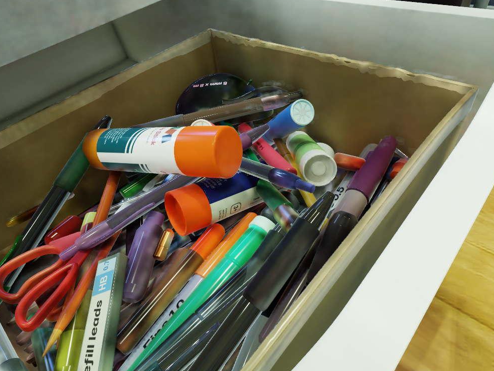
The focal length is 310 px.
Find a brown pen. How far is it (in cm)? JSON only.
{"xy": [281, 98], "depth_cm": 21.6}
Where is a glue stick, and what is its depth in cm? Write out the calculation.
Position in the image: (149, 152)
Edge pixels: (134, 128), (134, 172)
Span in the image = 172 − 128 = 44 px
Physical span ≈ 2.6 cm
Depth = focal length × physical span ÷ span in the image = 310 × 2.6 ÷ 44 = 18.3 cm
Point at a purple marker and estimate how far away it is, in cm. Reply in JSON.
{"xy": [378, 163], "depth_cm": 17.1}
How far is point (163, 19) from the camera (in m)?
0.38
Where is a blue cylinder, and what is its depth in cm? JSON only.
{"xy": [290, 124], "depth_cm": 19.0}
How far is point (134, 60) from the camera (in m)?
0.50
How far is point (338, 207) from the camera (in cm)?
15.6
